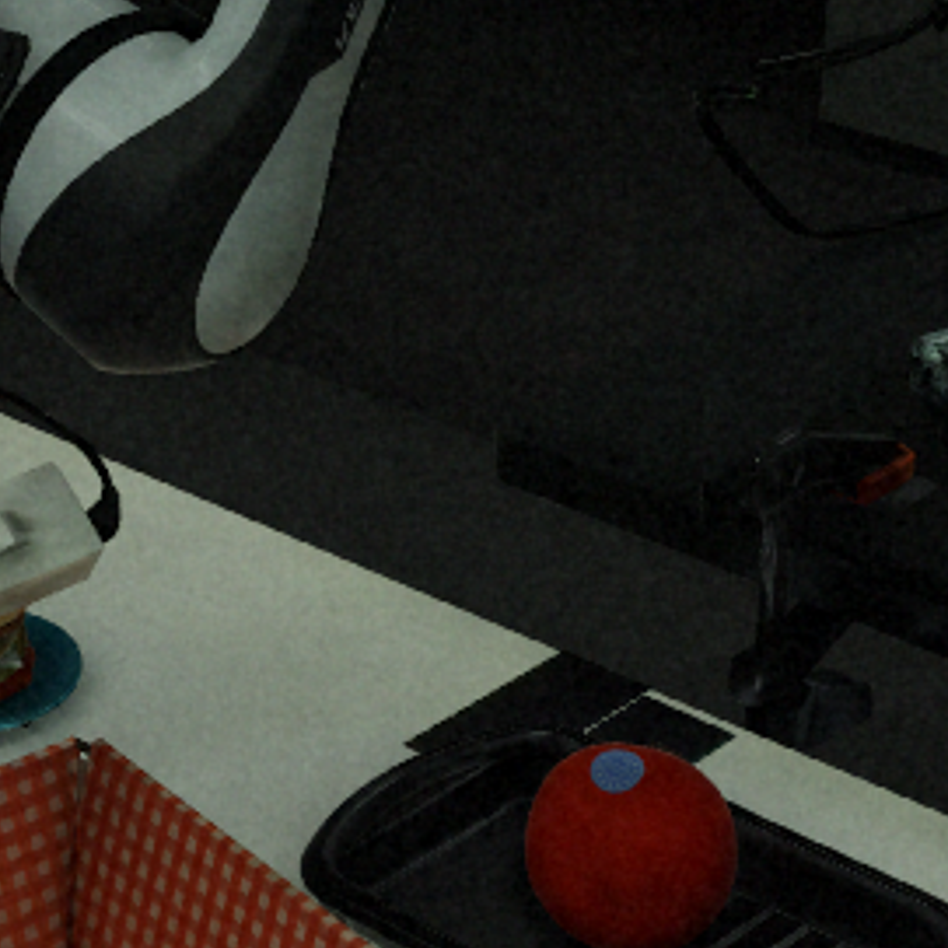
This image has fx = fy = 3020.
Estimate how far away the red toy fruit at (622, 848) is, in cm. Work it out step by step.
Actual size ≈ 7.9 cm
Edges: (525, 848), (737, 848)
Apparent size = 737 − 525 = 212 px
Depth = focal length × actual size ÷ apparent size = 3020 × 7.9 ÷ 212 = 112.5 cm
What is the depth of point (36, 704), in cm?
128.7
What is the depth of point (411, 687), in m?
1.32
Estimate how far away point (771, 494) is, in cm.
125.1
